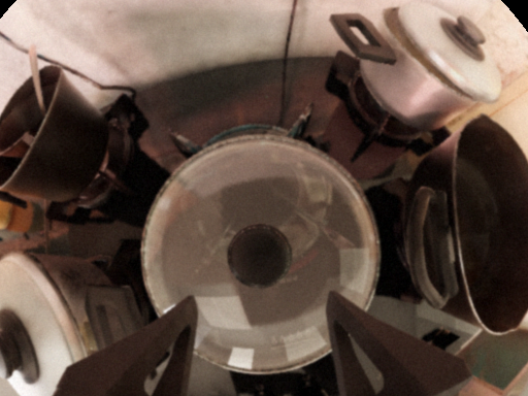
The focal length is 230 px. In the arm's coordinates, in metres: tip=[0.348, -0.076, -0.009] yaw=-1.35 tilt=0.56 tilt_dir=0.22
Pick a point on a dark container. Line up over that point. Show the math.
Dark container: pixel (51, 156)
Spot straight below the gripper: (260, 287)
Gap right in the picture ≈ -0.199 m
Gap up in the picture ≈ 0.113 m
Picture right, in the arm's axes = (cos(yaw), sin(yaw)) = (cos(-1.35), sin(-1.35)) = (0.219, -0.976)
Picture up, in the arm's axes = (-sin(yaw), cos(yaw)) = (0.976, 0.219)
Move = gap right · picture right + gap up · picture up = -0.199 · (0.219, -0.976) + 0.113 · (0.976, 0.219) = (0.067, 0.219) m
New position = tip + move = (0.348, -0.076) + (0.067, 0.219) = (0.415, 0.143) m
Length of the move = √(0.067² + 0.219²) = 0.229 m
Already lined up (within 0.02 m)? 0.229 ≥ 0.02, so no
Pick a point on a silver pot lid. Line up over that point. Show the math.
Silver pot lid: pixel (431, 42)
Spot straight below the gripper: (260, 287)
Gap right in the picture ≈ 0.184 m
Gap up in the picture ≈ 0.230 m
Picture right, in the arm's axes = (cos(yaw), sin(yaw)) = (cos(-1.35), sin(-1.35)) = (0.219, -0.976)
Picture up, in the arm's axes = (-sin(yaw), cos(yaw)) = (0.976, 0.219)
Move = gap right · picture right + gap up · picture up = 0.184 · (0.219, -0.976) + 0.230 · (0.976, 0.219) = (0.265, -0.129) m
New position = tip + move = (0.348, -0.076) + (0.265, -0.129) = (0.613, -0.205) m
Length of the move = √(0.265² + (-0.129)²) = 0.295 m
Already lined up (within 0.02 m)? 0.295 ≥ 0.02, so no
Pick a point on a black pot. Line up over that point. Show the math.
Black pot: pixel (485, 202)
Spot straight below the gripper: (260, 287)
Gap right in the picture ≈ 0.350 m
Gap up in the picture ≈ 0.084 m
Picture right, in the arm's axes = (cos(yaw), sin(yaw)) = (cos(-1.35), sin(-1.35)) = (0.219, -0.976)
Picture up, in the arm's axes = (-sin(yaw), cos(yaw)) = (0.976, 0.219)
Move = gap right · picture right + gap up · picture up = 0.350 · (0.219, -0.976) + 0.084 · (0.976, 0.219) = (0.159, -0.323) m
New position = tip + move = (0.348, -0.076) + (0.159, -0.323) = (0.507, -0.399) m
Length of the move = √(0.159² + (-0.323)²) = 0.360 m
Already lined up (within 0.02 m)? 0.360 ≥ 0.02, so no
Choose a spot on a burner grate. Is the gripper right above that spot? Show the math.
Burner grate: pixel (188, 143)
Spot straight below the gripper: (260, 287)
Gap right in the picture ≈ -0.080 m
Gap up in the picture ≈ 0.149 m
Picture right, in the arm's axes = (cos(yaw), sin(yaw)) = (cos(-1.35), sin(-1.35)) = (0.219, -0.976)
Picture up, in the arm's axes = (-sin(yaw), cos(yaw)) = (0.976, 0.219)
Move = gap right · picture right + gap up · picture up = -0.080 · (0.219, -0.976) + 0.149 · (0.976, 0.219) = (0.128, 0.111) m
New position = tip + move = (0.348, -0.076) + (0.128, 0.111) = (0.476, 0.035) m
Length of the move = √(0.128² + 0.111²) = 0.169 m
Lined up (within 0.02 m)? 0.169 ≥ 0.02, so no
